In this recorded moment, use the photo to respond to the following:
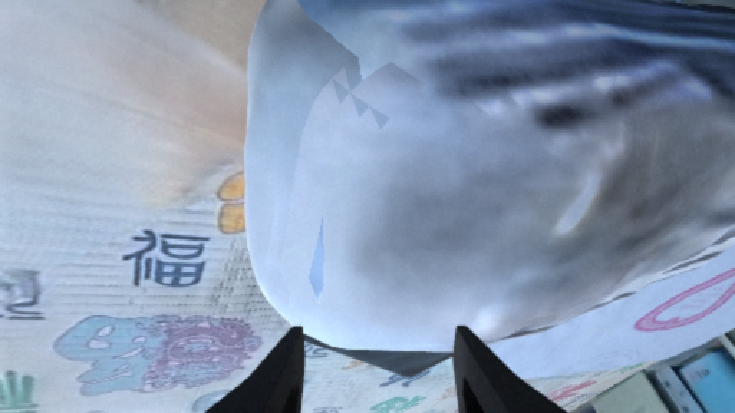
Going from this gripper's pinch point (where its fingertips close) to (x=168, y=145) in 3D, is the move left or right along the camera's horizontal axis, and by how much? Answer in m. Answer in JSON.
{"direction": "left", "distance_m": 0.117}

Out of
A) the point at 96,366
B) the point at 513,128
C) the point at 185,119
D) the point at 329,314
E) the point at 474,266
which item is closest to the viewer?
the point at 513,128

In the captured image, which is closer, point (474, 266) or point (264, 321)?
point (474, 266)

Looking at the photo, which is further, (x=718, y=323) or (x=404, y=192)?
(x=718, y=323)

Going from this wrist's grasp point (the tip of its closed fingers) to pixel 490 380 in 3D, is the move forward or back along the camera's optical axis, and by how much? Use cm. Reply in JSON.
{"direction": "back", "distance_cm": 3.8}

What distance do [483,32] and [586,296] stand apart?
11.5cm

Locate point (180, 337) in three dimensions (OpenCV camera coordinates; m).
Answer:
(-0.164, 0.115, 0.419)

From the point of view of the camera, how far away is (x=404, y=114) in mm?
132

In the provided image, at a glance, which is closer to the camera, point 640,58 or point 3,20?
point 640,58

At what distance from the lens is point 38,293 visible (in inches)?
13.01

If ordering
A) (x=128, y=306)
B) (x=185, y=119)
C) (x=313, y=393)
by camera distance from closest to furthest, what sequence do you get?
(x=185, y=119), (x=128, y=306), (x=313, y=393)

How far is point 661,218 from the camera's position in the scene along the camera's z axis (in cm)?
17.1

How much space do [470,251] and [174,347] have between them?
1.179 feet

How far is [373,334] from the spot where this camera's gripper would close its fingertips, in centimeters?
5.4

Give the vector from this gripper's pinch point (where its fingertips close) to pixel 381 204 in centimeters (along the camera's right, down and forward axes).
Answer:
(0.1, -4.1, 0.7)

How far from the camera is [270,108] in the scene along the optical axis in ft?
0.49

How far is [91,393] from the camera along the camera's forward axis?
45.9cm

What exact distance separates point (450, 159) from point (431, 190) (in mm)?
12

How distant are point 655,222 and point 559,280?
0.04m

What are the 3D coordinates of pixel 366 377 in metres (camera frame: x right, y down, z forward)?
(-0.001, 0.218, 0.608)

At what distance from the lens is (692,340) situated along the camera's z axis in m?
0.96

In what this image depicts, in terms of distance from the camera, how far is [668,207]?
16.9 centimetres

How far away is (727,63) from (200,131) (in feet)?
0.81

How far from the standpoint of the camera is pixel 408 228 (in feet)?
0.51

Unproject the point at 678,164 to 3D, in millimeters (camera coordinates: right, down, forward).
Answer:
(104, -14, 160)

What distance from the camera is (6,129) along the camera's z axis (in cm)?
24.1

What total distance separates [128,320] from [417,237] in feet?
1.03
